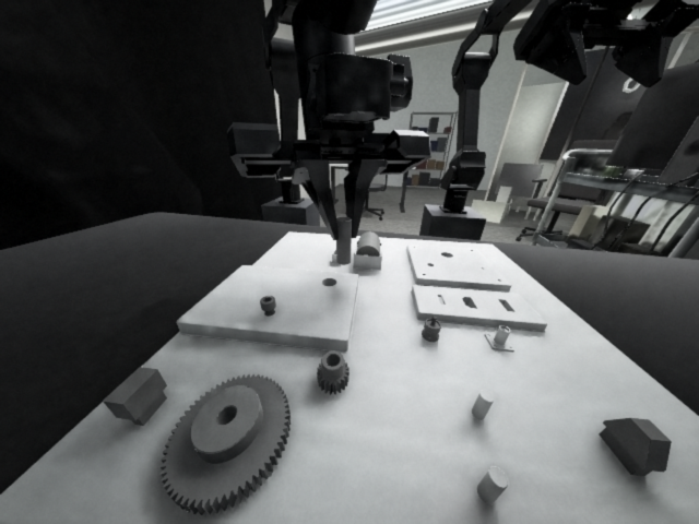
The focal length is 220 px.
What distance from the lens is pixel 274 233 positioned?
444mm

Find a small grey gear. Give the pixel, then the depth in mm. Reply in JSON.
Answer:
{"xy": [329, 374], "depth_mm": 144}

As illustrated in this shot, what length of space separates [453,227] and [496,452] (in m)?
0.56

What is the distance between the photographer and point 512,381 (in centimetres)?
15.9

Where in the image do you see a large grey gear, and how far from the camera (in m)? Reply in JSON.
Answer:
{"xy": [253, 433], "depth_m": 0.115}

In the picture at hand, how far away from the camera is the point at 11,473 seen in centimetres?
11.5

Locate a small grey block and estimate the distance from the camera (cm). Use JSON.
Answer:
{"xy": [640, 454], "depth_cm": 11.0}

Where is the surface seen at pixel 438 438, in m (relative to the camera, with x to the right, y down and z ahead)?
(0.052, 0.103, 0.127)

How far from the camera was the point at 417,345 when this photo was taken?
0.614 feet

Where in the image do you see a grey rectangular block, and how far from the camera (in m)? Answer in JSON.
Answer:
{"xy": [139, 394], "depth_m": 0.123}

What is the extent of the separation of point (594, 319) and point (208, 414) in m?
0.35

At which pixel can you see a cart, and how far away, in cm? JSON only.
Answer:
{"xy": [609, 185], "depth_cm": 91.0}

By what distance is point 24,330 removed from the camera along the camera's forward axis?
202 millimetres

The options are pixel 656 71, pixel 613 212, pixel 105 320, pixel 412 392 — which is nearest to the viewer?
pixel 412 392

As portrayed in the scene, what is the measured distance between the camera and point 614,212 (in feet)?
3.68

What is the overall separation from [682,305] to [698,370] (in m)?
0.14

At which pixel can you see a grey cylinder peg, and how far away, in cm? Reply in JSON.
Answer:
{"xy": [344, 248], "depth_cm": 22.8}

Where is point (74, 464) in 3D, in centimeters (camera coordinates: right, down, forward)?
(-14.3, 10.5, 11.3)

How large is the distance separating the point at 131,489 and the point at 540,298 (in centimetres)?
36.3

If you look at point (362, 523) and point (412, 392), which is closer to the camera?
point (362, 523)

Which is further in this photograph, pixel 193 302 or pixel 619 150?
pixel 619 150

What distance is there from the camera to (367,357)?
0.575ft

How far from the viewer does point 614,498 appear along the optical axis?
106 mm
